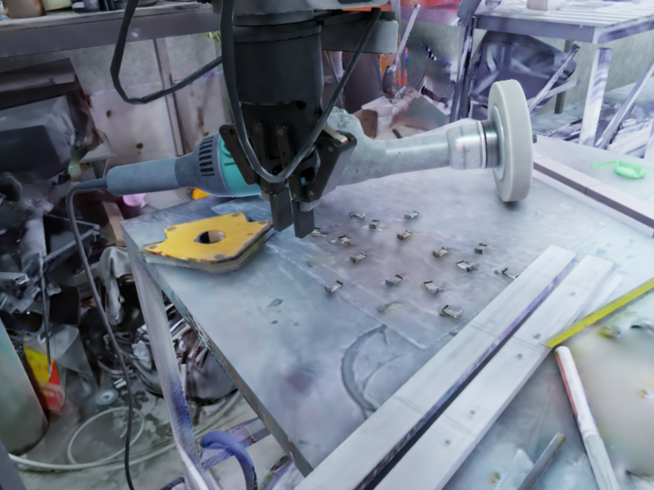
So is the yellow-orange welding magnet near [199, 244] further from the camera than 1 meter, would you say?
A: No
B: Yes
A
Compute the depth of the long yellow strip near [620, 303] in camera coordinates.
A: 0.43 meters
B: 0.76 meters
A
Camera-wise, the power polisher near [508, 121] or the point at [139, 139], which is closer?
A: the point at [139, 139]
B: the power polisher near [508, 121]
B
What depth does the camera see the point at [123, 87] at?
A: 3.07 meters
B: 2.12 meters
B
Estimate the distance from the camera to the point at [416, 288].
A: 0.78 meters
B: 0.48 meters
C: 1.27 meters
B
distance camera the point at [128, 343]
A: 1.52 meters
B: 0.34 meters
C: 0.71 meters
D: 0.16 meters
A
Does the point at [399, 119] fall at a range of less than 3 meters from the camera?
A: No
B: Yes
B
